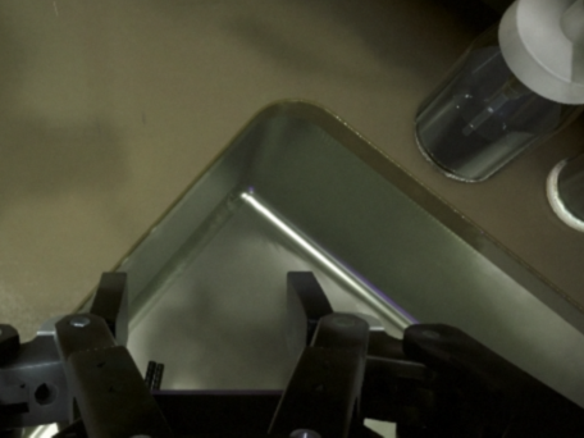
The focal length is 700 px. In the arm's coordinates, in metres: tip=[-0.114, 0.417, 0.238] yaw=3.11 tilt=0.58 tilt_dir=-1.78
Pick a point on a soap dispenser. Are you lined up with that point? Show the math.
Soap dispenser: pixel (482, 136)
Going straight down, the gripper lands at: (154, 374)
Gap right in the image ≈ 0.156 m
Gap up in the image ≈ 0.104 m
Image right, in the arm's axes = (cos(yaw), sin(yaw)) = (cos(3.11), sin(3.11)) = (-1.000, 0.032)
Image up, in the arm's axes = (-sin(yaw), cos(yaw)) = (-0.032, -1.000)
Move = gap right * image right + gap up * image up = 0.156 * (-1.000, 0.032) + 0.104 * (-0.032, -1.000) = (-0.159, -0.099) m
Goal = tip + move = (-0.114, 0.417) + (-0.159, -0.099) = (-0.273, 0.318) m
Distance to move = sqrt((-0.159)^2 + (-0.099)^2) = 0.187 m
Lined up (within 0.02 m)? 0.187 >= 0.02, so no
